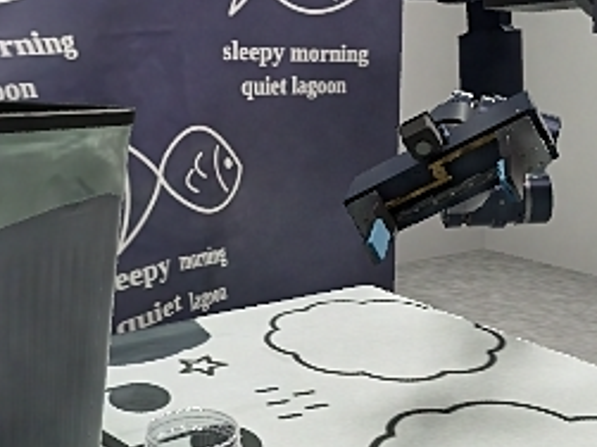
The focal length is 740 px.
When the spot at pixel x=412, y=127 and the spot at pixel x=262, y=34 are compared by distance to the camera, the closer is the spot at pixel x=412, y=127.
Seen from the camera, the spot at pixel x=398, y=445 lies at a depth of 63.4 centimetres.
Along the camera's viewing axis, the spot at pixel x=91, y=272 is 52.0 centimetres out.
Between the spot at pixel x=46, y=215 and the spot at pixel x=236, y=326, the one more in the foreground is the spot at pixel x=46, y=215.
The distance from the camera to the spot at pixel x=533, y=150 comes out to 54.0 centimetres.
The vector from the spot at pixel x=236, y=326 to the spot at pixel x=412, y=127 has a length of 44.0 centimetres.
